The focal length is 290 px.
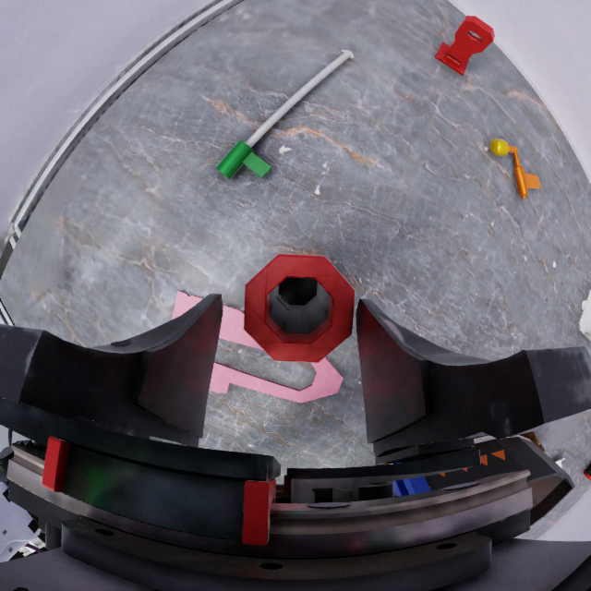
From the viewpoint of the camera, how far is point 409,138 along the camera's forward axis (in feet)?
0.754

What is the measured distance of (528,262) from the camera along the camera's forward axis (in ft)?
0.808

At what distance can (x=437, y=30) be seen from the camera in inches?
8.12

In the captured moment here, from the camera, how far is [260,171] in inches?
8.85

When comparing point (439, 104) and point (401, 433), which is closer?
point (401, 433)

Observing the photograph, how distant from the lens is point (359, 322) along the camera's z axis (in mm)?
147

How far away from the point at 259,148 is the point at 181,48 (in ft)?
0.524

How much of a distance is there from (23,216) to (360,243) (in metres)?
0.428

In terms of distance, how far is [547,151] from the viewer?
0.226 meters

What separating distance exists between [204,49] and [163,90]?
61 mm

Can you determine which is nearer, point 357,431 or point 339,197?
point 339,197

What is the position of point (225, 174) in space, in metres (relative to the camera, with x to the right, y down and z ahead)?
(-0.057, -0.099, 0.222)

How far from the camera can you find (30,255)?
0.806 feet

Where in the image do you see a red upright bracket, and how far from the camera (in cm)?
[461, 43], 17.5 cm

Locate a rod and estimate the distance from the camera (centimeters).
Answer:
(232, 159), 21.8 centimeters

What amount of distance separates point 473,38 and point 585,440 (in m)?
0.636

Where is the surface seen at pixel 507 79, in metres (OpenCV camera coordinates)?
(0.252, -0.257, 0.213)

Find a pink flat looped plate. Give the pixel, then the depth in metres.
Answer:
[324,370], 0.259 metres

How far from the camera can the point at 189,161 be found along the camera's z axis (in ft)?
0.768

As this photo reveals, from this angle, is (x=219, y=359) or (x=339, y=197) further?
(x=219, y=359)
